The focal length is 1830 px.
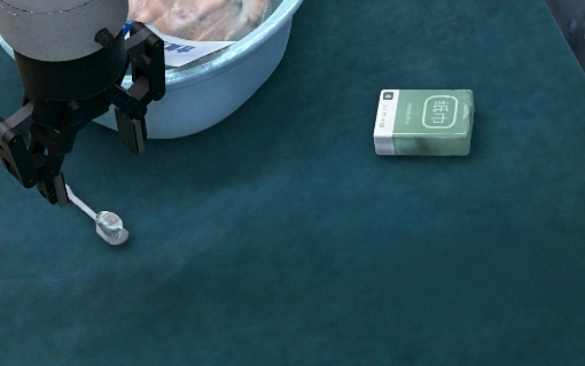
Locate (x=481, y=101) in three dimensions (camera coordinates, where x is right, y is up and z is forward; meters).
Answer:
(0.148, 0.064, 1.431)

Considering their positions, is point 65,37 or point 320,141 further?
point 320,141

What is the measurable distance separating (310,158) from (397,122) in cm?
7.4

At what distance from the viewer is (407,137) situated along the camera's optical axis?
1.38 meters

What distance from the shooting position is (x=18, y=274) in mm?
1368

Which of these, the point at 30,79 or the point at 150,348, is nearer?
the point at 30,79

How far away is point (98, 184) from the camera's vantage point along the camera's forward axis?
142.5cm

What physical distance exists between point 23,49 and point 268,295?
0.27 m

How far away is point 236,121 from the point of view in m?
1.45

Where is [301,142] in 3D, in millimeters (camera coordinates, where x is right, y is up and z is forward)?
(7, 31, 1426)

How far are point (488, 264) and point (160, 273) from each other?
241mm

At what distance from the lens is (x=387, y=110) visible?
1404 mm

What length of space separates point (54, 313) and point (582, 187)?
40.0cm

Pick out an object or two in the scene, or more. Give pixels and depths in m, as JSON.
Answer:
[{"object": "white long-handled utensil", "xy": [116, 233], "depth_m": 1.366}]

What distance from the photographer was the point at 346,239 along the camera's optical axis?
1348mm

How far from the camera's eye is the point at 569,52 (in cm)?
145.7

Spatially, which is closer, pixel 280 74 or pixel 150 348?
pixel 150 348

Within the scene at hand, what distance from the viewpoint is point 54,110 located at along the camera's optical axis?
1241 millimetres
